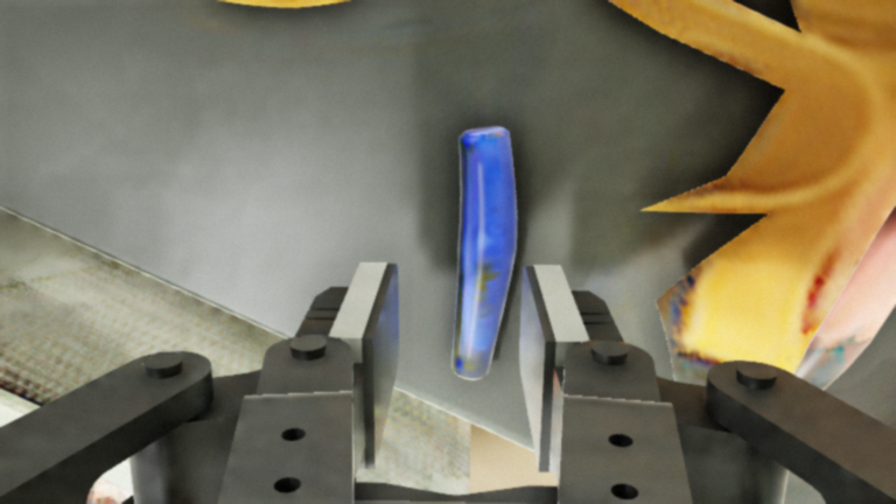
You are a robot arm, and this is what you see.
Prompt: Under 3cm from my fingertips to point (523, 42)? Reply YES or NO.
Response: NO

Prompt: Is the pointing axis of your fingers within 3.9cm of the blue pen cap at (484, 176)? Reply YES or NO.
Response: YES

Prompt: I need to center on point (179, 300). Shift left or right?
Response: Left

Prompt: How far is point (446, 329) laterally from where the fingertips are?
Response: Left by 0.3cm

Prompt: Approach-axis distance from fingertips to the blue pen cap, please.
Response: ~2.1cm

